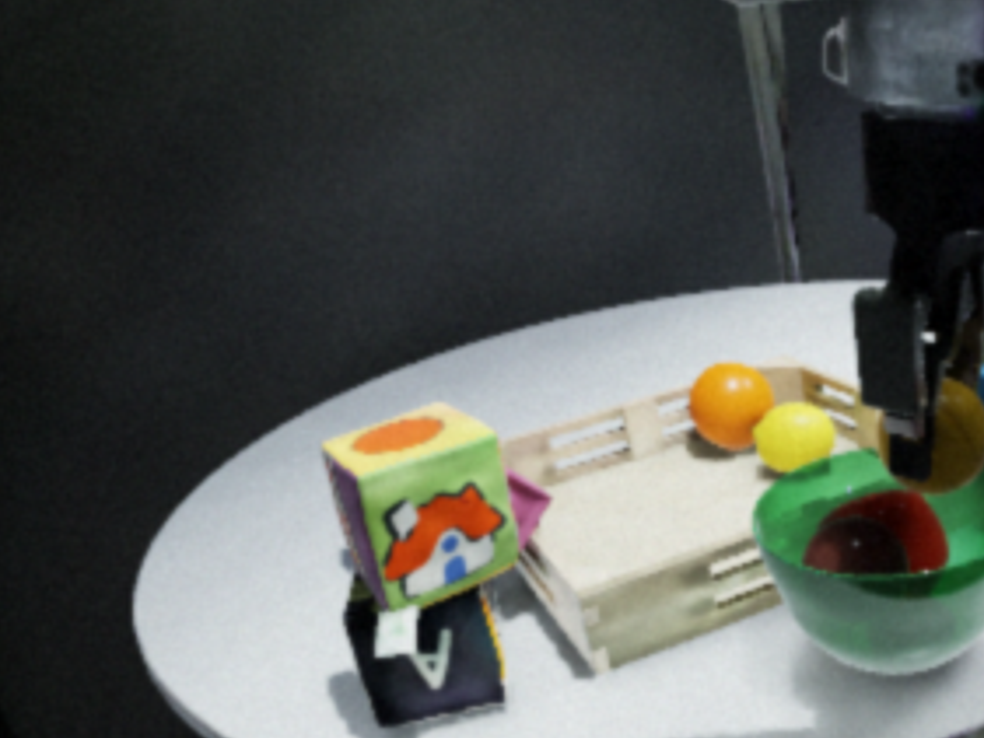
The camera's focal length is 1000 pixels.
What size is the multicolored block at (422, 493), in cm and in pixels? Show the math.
Real span: about 10.1 cm
Opposite edges: (397, 416), (456, 594)
Span in pixels = sqrt((456 - 397)^2 + (594 - 416)^2) = 188 px
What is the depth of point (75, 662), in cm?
144.2
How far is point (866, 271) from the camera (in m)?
1.63
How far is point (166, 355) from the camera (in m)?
1.37
